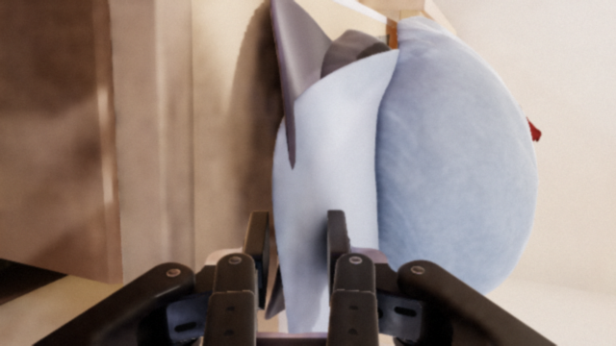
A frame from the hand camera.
Input: Work out how far the spot at (200,89) is from the camera's viewpoint. Measure in inches. No need to be exact.
Output: 7 in
Input: From the camera, how far is the spot at (375,149), in inches? No need to be exact.
Output: 8 in
Input: camera to the spot at (394,281) distance pls
Measure in inches. No need to be exact.
Output: 6 in
Input: The spot at (560,249) and the spot at (96,195): which one is nearer to the camera?
Output: The spot at (96,195)
Input: How far away from the viewer does the spot at (534,94) sit, in inches? No need to be exact.
Output: 37 in
